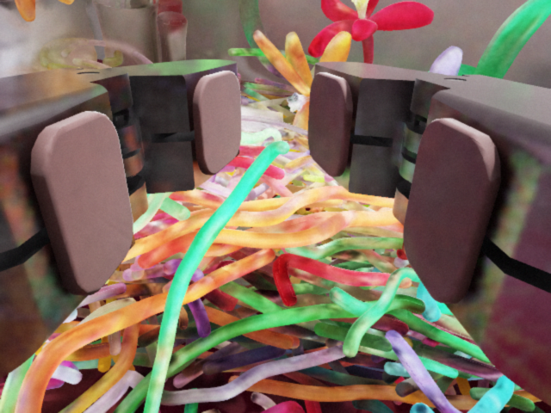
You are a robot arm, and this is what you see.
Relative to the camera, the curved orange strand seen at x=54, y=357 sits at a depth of 0.11m.
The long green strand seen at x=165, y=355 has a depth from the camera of 0.13m.
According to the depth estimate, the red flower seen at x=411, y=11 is 0.25m from the camera.
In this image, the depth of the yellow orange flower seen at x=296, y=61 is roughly 0.28m.
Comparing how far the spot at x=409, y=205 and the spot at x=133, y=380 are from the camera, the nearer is the spot at x=409, y=205.
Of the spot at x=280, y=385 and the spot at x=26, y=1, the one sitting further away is the spot at x=26, y=1.
